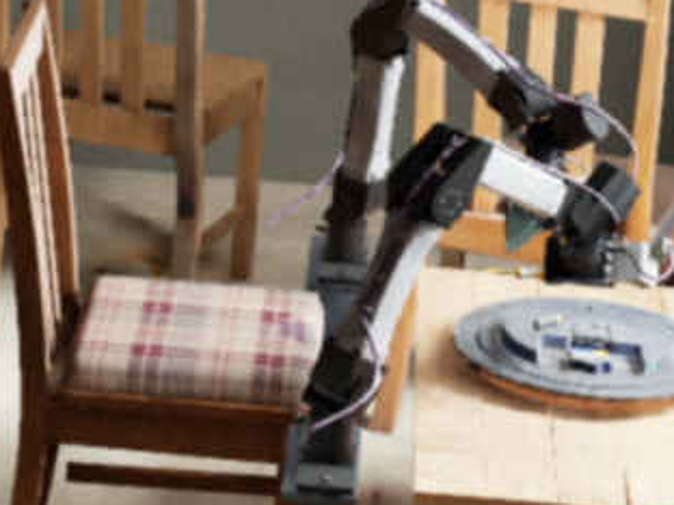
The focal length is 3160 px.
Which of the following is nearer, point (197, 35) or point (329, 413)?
point (329, 413)

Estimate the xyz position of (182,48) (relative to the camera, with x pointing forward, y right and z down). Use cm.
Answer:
(551.9, -26.9, -35.6)

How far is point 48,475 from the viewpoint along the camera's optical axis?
4731 millimetres

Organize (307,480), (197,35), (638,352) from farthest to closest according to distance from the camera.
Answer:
(197,35), (638,352), (307,480)

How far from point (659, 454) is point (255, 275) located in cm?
191.5

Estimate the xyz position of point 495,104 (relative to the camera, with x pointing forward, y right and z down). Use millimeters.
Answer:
(4588, 231, -215)

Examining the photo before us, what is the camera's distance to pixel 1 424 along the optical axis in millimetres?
5315

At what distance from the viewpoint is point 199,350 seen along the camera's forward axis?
4375mm

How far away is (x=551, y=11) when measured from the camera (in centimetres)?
505.5

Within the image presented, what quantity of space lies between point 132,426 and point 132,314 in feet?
0.751

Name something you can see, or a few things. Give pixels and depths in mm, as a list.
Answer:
- plaid seat cushion [258, 355]: 4376 mm
- wooden chair [124, 76]: 5595 mm
- large round grey disc [659, 367]: 4461 mm

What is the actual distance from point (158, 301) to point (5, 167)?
43.4cm

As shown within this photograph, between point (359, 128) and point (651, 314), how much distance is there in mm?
519

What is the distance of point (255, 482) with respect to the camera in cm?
474.0

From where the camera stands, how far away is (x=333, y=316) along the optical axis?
485.7cm

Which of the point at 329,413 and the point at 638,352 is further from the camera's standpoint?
the point at 638,352

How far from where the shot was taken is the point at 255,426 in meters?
4.306

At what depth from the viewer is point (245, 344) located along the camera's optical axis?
441.1cm
